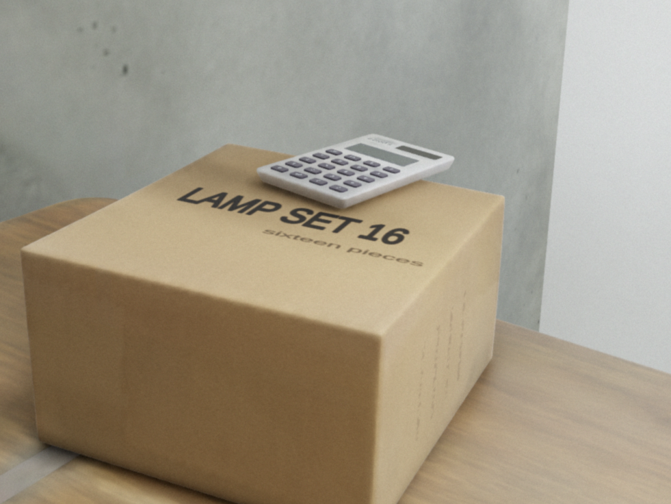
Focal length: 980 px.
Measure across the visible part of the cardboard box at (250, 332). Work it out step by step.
Real size ~ 19.6 cm
Edges: (23, 287), (477, 378)
Size in pixels = sqrt((477 - 23)**2 + (378 - 287)**2) = 463 px
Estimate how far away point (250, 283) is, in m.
0.360
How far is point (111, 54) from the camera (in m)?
0.676
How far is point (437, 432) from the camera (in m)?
0.419
